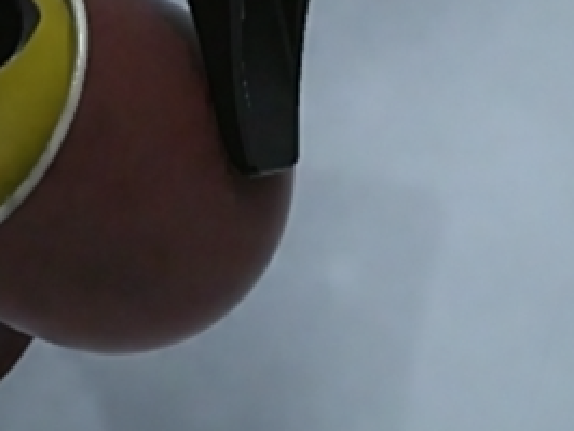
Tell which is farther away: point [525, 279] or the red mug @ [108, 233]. point [525, 279]
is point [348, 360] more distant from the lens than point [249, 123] yes
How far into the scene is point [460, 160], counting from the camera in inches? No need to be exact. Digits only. 18
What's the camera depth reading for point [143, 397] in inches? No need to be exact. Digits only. 20
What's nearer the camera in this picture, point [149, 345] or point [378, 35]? point [149, 345]
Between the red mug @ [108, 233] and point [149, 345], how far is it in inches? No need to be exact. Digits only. 2
